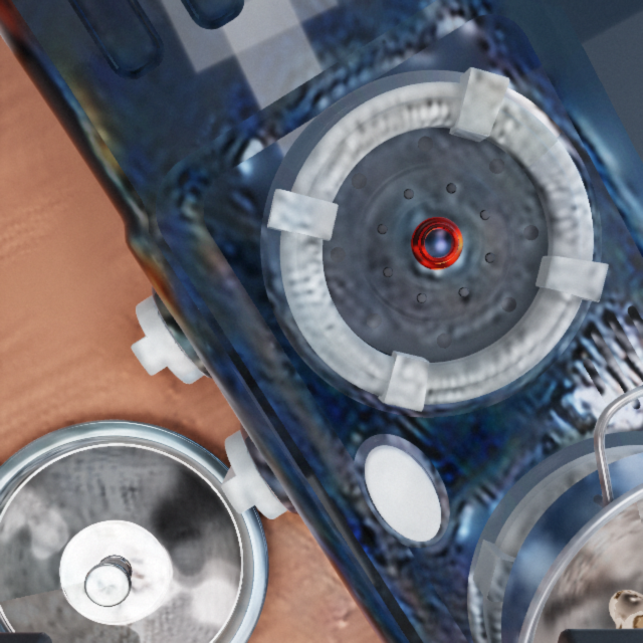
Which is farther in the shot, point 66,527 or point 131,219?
point 66,527

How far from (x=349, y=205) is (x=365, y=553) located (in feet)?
0.305

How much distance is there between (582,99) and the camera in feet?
0.557

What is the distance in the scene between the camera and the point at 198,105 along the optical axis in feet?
0.536

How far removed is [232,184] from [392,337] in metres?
0.057

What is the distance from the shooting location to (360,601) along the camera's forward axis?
7.14 inches

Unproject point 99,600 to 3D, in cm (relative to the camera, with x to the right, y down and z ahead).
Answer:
(-6.9, 8.7, 20.2)

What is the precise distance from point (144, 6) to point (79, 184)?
6.5 centimetres

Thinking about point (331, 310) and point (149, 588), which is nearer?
point (331, 310)

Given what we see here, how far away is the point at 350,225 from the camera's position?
0.553 feet

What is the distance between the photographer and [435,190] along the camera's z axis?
0.550 feet

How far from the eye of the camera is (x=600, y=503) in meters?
0.144

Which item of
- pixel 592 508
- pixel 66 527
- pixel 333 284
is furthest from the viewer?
pixel 66 527

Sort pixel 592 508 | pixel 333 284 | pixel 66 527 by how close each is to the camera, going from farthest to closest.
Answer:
pixel 66 527, pixel 333 284, pixel 592 508

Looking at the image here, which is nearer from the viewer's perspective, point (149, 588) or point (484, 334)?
point (484, 334)

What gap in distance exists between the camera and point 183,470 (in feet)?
0.700

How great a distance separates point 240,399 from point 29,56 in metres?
0.101

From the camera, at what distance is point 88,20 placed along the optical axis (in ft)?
0.521

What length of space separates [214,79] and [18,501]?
0.482ft

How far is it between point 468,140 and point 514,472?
0.090m

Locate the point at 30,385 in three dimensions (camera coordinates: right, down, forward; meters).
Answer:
(-0.094, 0.021, 0.210)

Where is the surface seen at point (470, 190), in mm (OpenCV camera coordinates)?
(39, -34, 168)

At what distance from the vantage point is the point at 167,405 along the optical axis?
0.698ft
